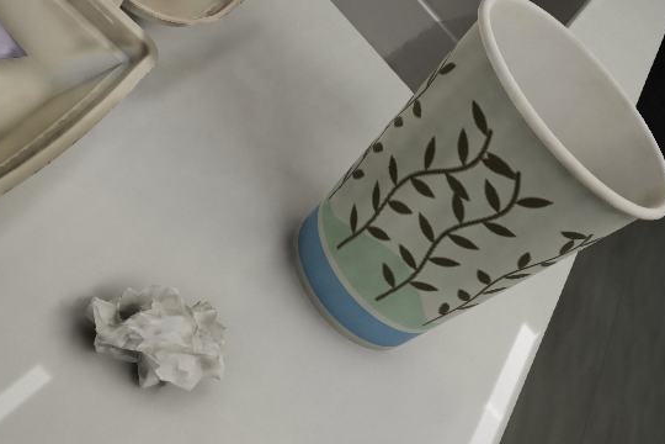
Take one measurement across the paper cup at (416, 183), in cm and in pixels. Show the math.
Physical size: about 13.2 cm
Edge pixels: (291, 245), (619, 85)
Size in the image = sqrt((619 - 291)^2 + (245 - 85)^2) = 365 px
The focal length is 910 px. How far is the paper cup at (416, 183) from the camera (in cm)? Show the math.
Distance = focal length * physical size / size in the image = 910 * 13.2 / 365 = 32.9 cm
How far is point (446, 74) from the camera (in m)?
0.29
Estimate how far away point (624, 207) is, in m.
0.26
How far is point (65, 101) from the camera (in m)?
0.27
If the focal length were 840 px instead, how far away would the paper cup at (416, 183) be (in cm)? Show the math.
Distance = focal length * physical size / size in the image = 840 * 13.2 / 365 = 30.4 cm
